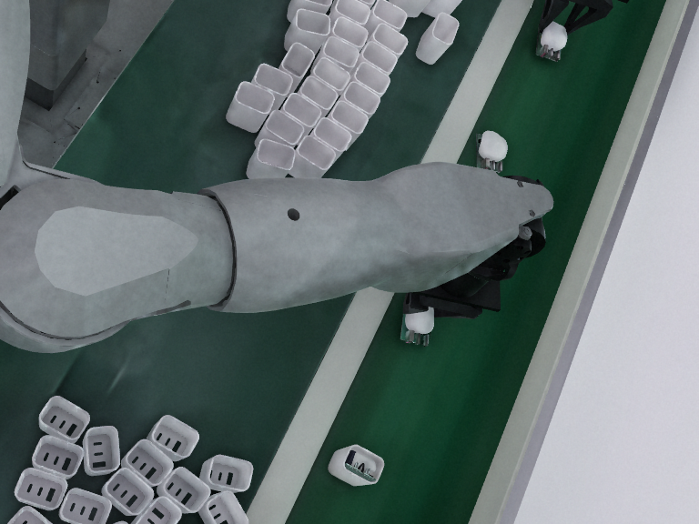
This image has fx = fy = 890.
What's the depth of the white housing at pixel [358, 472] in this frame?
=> 36.5 inches
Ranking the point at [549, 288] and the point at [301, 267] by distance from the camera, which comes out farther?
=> The point at [549, 288]
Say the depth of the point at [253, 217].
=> 25.8 inches
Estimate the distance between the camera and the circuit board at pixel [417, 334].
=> 40.3 inches
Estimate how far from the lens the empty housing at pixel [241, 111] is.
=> 39.6 inches
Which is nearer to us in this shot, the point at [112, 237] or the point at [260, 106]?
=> The point at [112, 237]
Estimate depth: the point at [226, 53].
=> 41.9 inches
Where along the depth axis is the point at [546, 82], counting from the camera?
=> 48.2 inches
